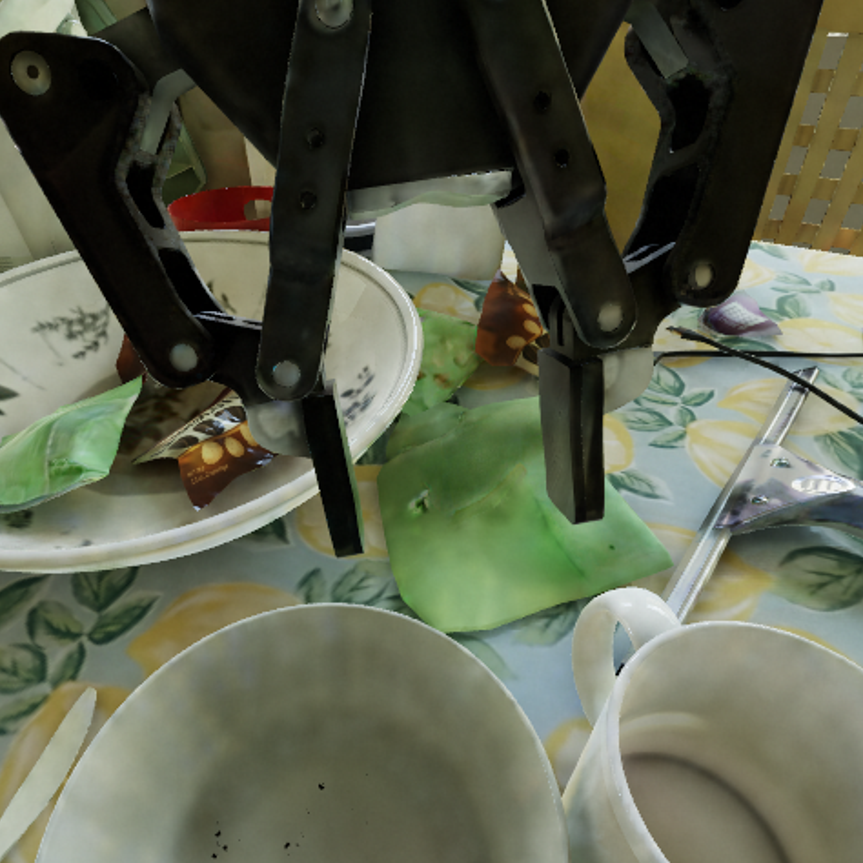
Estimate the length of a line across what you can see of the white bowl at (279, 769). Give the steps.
True span ≈ 14.8 cm
Opposite edges: (44, 832), (568, 832)
Span in pixels = 568 - 44 = 524 px
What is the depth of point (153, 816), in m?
0.20
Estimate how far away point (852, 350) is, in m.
0.44
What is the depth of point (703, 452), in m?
0.36
